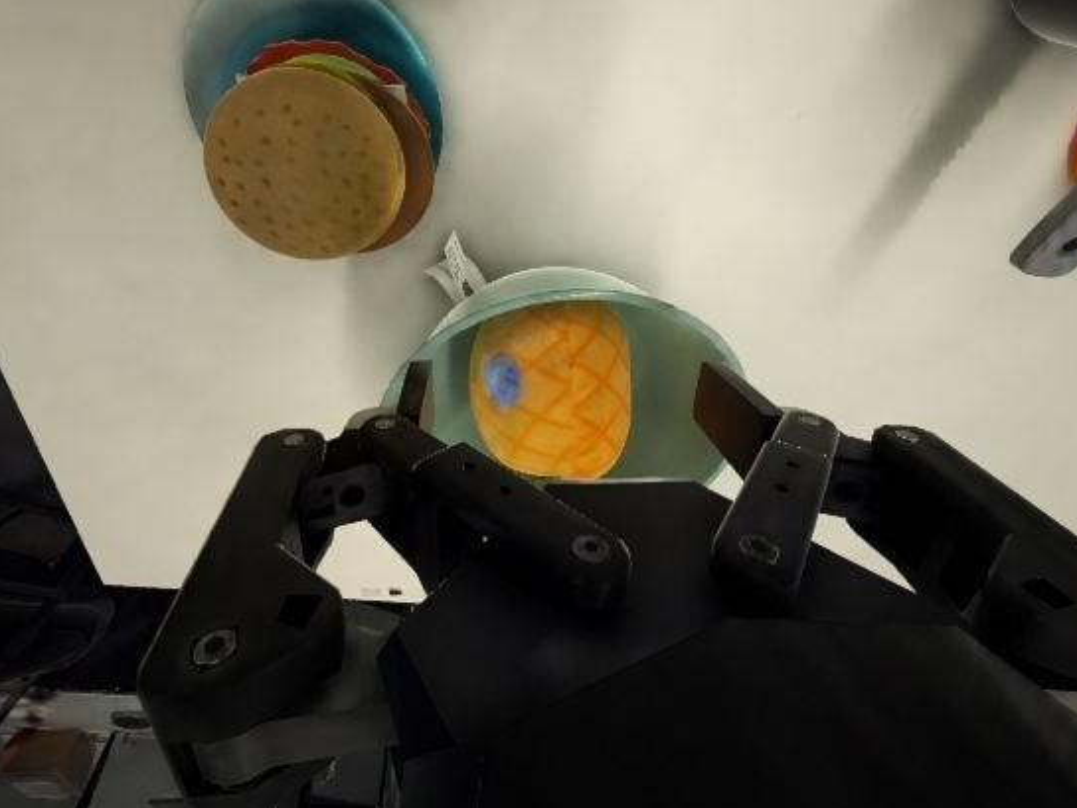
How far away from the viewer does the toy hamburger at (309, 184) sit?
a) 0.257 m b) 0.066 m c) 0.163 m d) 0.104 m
c)
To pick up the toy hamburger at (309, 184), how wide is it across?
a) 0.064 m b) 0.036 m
a)
